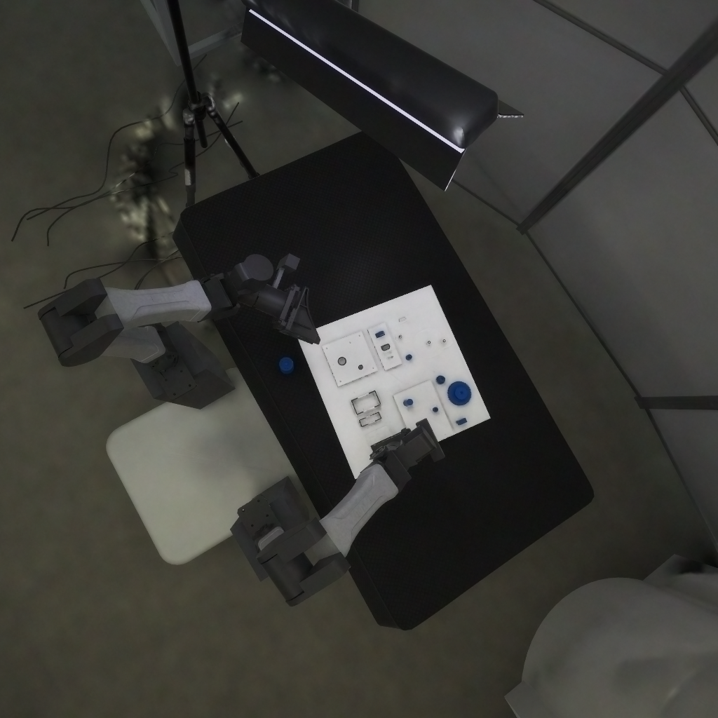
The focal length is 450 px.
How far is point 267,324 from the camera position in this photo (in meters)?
1.150

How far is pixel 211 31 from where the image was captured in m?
2.084

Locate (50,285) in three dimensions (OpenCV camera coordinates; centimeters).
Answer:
(-123.6, -29.6, 181.6)

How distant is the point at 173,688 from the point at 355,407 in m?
1.359

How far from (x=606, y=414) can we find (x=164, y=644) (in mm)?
2023

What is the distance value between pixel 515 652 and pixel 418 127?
2046 millimetres

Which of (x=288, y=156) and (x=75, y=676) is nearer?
(x=75, y=676)

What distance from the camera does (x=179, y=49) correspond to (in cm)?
87.8

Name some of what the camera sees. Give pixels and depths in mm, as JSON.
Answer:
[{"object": "light fixture", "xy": [441, 116], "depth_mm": 386}]

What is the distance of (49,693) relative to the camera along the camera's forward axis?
159.6 centimetres

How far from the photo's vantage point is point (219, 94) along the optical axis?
2.039m

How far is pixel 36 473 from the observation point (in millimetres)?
1702

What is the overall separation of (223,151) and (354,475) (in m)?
1.605

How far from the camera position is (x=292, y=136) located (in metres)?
2.052

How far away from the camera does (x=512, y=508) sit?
3.785 feet

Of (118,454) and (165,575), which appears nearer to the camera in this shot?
(118,454)

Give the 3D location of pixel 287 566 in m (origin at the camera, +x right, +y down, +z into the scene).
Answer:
(-0.108, 0.311, 0.682)

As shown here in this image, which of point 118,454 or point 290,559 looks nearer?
point 290,559
